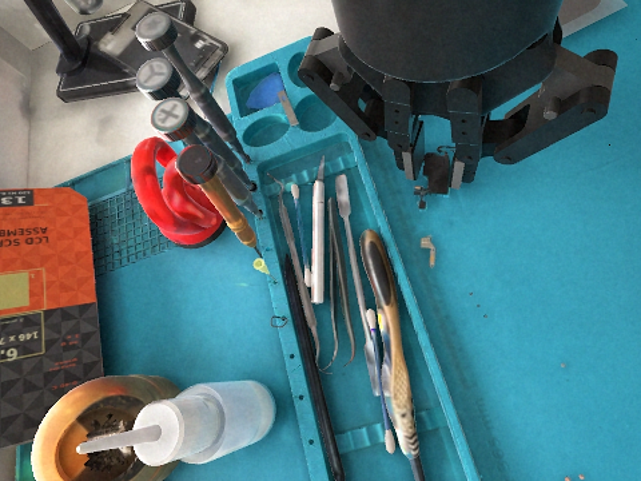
What distance separates the spot at (83, 342) from the camera?
1. 14.1 cm
2. 19.7 cm
3. 27.7 cm
3

Please tell me the depth of the black spudger seen at (310, 356) as seen from the camera.
1. 23.8 cm
2. 34.8 cm
1

how far past the grey screwdriver seen at (154, 30) is the black phone module seen at (437, 171), depth-wise
1. 4.4 cm
2. 9.1 cm
3. 3.0 cm
4. 6.3 cm
4

Let me know how far beyond the white squeeze bottle seen at (250, 409) the black microscope seen at (107, 76) sits along the viewing direction.
1. 16.8 cm
2. 7.8 cm
3. 36.2 cm
1

